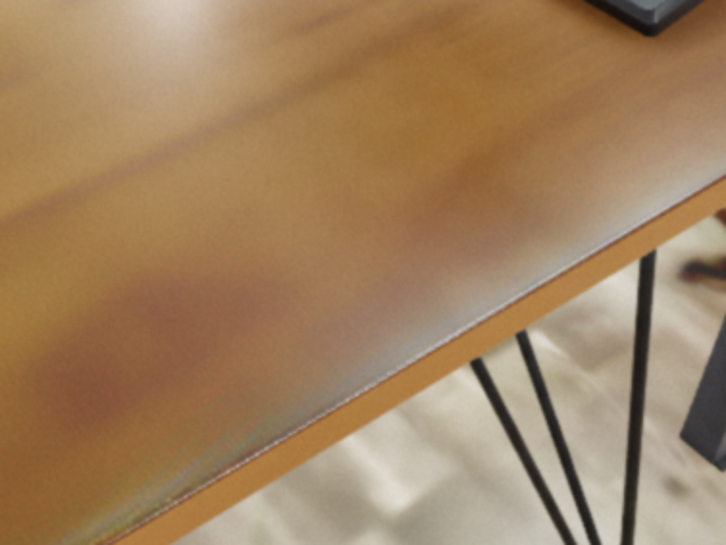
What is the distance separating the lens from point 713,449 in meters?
1.477

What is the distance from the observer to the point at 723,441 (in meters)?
1.467

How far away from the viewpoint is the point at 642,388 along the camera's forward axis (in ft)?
3.579

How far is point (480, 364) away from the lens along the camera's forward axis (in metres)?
1.064

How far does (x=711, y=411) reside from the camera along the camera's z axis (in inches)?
57.21
